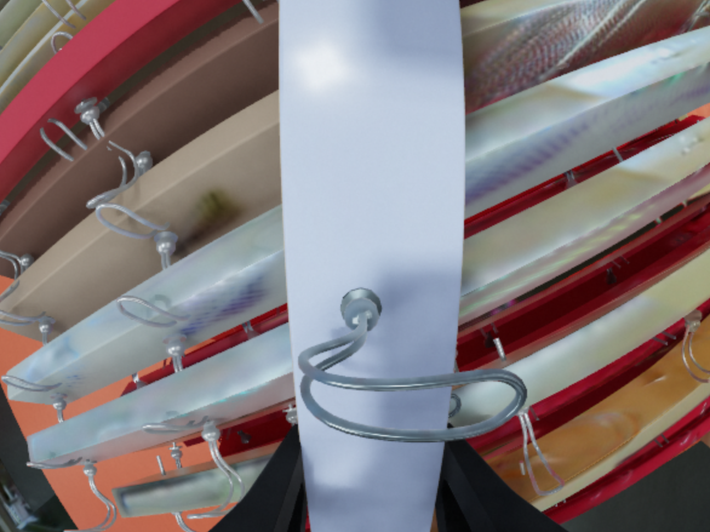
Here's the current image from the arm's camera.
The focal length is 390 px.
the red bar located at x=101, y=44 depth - 8.4 cm.
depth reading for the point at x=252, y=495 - 6.3 cm.
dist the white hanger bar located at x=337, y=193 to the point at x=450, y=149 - 2.2 cm.
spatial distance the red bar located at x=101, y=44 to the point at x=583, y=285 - 25.2 cm.
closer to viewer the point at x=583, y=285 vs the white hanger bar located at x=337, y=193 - The white hanger bar located at x=337, y=193.
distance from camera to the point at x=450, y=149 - 6.8 cm.
